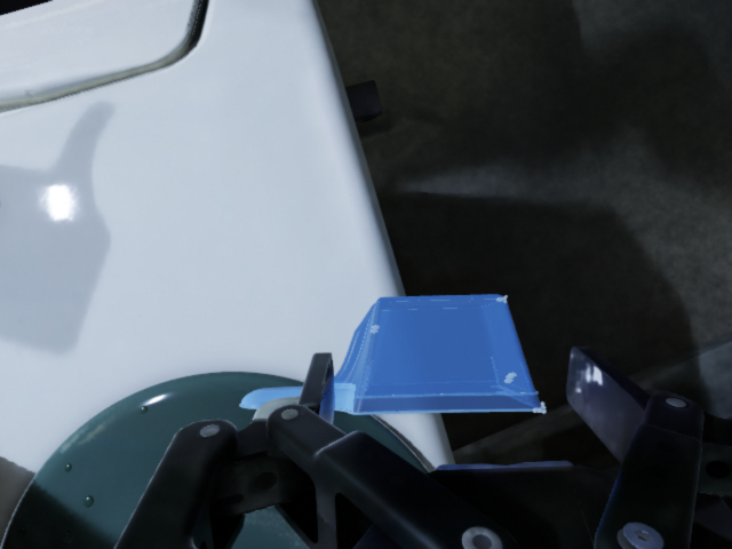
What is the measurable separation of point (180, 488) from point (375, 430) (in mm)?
139

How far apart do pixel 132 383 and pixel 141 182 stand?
0.105m

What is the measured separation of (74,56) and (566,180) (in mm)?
1157

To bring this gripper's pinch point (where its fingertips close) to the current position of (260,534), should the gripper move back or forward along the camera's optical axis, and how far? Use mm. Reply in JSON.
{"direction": "forward", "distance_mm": 39}

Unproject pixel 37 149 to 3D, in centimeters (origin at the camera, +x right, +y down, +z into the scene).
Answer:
(-17.4, -6.6, 23.0)

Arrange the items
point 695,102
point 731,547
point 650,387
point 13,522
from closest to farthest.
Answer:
point 731,547, point 13,522, point 650,387, point 695,102

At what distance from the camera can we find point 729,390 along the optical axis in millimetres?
1053

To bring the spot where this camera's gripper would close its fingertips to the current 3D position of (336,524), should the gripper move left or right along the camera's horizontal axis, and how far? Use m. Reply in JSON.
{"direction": "left", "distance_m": 0.037}

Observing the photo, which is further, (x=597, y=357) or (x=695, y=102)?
(x=695, y=102)

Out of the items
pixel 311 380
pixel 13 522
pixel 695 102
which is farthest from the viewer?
pixel 695 102

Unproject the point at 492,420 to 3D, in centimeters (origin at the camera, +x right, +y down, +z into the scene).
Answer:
(34.5, 39.7, 114.1)

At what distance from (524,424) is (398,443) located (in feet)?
3.382

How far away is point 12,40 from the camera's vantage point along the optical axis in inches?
11.08

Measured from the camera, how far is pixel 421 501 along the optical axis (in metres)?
0.073

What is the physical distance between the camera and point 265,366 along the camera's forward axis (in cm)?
22.0

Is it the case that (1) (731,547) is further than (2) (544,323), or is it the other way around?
(2) (544,323)

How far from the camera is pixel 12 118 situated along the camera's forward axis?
0.238 meters

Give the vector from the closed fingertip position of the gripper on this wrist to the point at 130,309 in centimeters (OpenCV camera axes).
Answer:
(-15.3, -1.6, 5.7)

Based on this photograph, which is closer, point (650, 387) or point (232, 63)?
point (232, 63)

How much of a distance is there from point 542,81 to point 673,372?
0.843 metres

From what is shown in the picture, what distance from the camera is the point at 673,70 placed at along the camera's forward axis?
1141mm

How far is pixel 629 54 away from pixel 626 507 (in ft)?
4.692

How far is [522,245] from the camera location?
114.8 centimetres

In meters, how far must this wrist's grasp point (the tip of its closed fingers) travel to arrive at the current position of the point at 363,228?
0.087

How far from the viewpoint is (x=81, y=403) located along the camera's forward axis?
22.4 centimetres

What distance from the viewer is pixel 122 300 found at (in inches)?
8.83

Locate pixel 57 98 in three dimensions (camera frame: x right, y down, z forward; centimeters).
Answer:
(-17.9, -10.2, 25.3)
